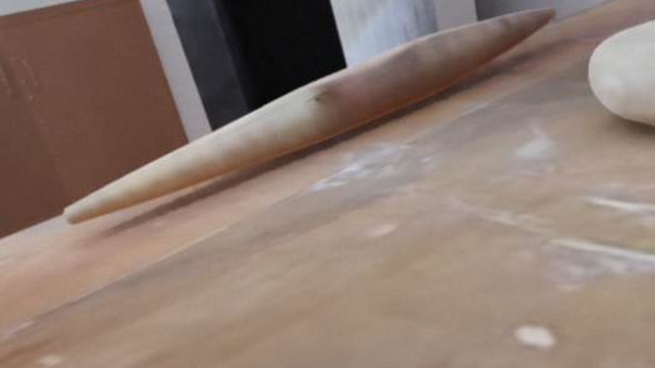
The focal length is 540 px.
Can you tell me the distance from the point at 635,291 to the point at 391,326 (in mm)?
51

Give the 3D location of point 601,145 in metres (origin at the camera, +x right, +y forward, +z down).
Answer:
(0.094, 0.181, -0.013)

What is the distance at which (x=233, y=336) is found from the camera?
135 millimetres

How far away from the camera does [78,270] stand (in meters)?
0.204

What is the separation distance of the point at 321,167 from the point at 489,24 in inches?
6.10

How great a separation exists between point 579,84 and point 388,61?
9.5cm

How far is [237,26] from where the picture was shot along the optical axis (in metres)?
0.603

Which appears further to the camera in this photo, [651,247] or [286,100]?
[286,100]

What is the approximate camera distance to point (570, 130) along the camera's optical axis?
202 millimetres

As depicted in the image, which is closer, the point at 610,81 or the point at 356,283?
the point at 356,283

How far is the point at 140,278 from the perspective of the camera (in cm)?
18.2

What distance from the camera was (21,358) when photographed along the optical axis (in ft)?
0.506

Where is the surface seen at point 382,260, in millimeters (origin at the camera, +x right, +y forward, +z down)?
(15, 149, 21)

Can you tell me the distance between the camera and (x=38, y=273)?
0.212 metres

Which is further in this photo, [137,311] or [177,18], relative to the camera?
[177,18]

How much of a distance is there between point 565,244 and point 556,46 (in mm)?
262

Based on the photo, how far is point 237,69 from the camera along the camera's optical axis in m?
0.620
